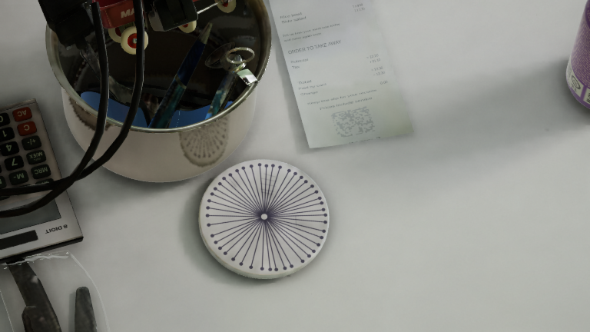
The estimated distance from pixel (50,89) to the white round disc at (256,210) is 0.20 meters.
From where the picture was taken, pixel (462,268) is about 1.83 meters away.
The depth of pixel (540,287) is 1.82 meters.
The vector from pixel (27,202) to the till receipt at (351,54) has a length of 0.30 meters.
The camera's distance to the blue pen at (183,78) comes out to 1.82 meters.
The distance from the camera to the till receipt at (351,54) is 1.92 meters.
